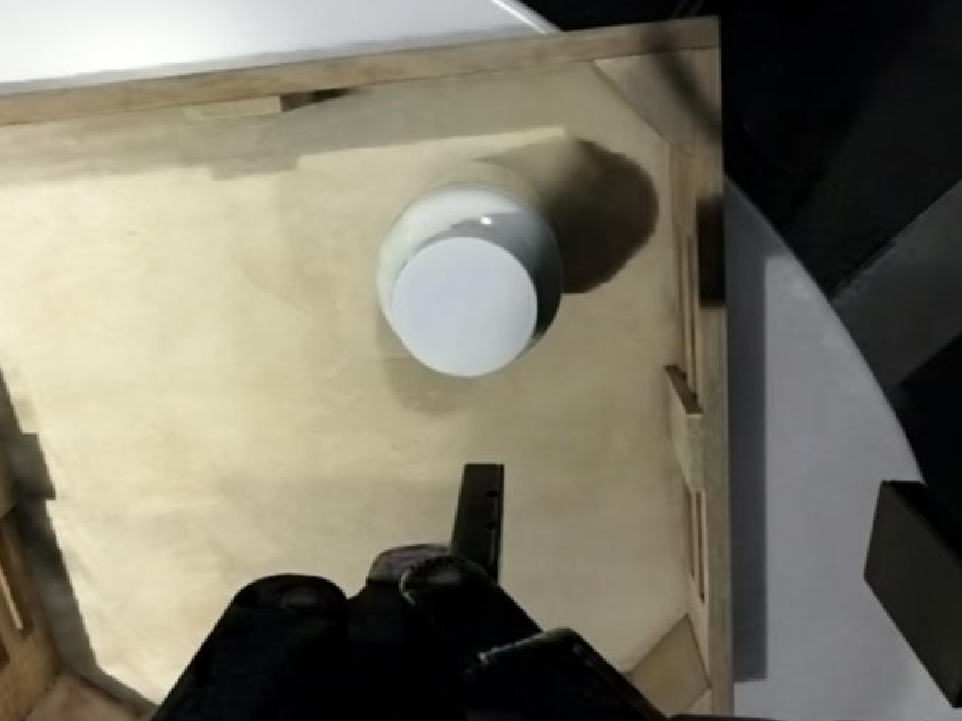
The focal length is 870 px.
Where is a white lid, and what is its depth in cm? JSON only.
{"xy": [483, 285], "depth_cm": 23.3}
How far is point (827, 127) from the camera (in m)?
1.372
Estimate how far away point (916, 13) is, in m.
1.320
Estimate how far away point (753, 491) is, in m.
0.369
